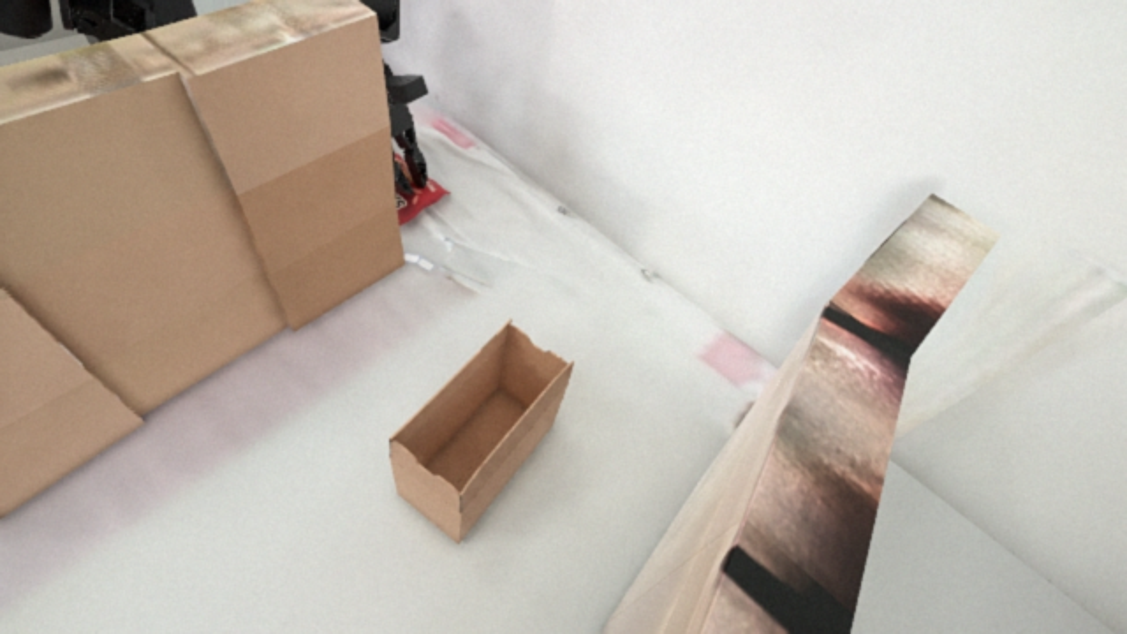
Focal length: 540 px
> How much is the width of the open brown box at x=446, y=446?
about 253 mm
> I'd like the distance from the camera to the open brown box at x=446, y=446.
about 768 mm
